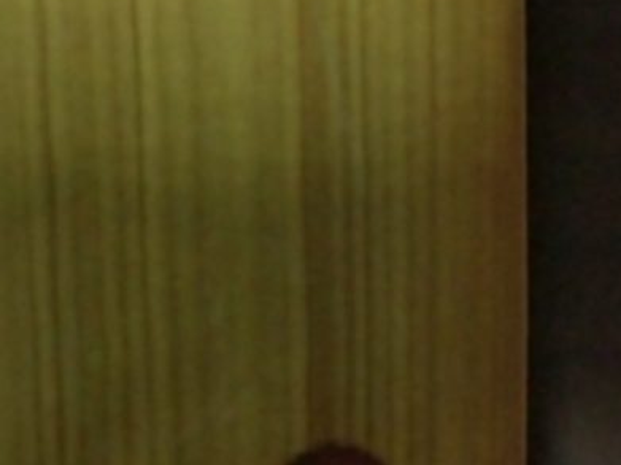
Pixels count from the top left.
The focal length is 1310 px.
Give me the range from the camera to the point at (199, 32). Tell me briefly. Answer: 90 mm.
If I'm looking through this camera, how far away is the point at (261, 294)? Tell me briefly. Answer: The camera is 91 mm from the point at (261, 294).
closer one? the point at (258, 113) / the point at (561, 16)
Tell me briefly. Answer: The point at (258, 113), it seems.
dist the point at (199, 32) to the point at (261, 294)? Tell me briefly. Answer: I get 18 mm.
Looking at this photo, what's the depth of the point at (281, 375)? Tell me briefly. Answer: The depth is 91 mm.
Let me check the distance from the point at (281, 375) to the point at (258, 113). Tell me briefly. Answer: It comes to 18 mm.
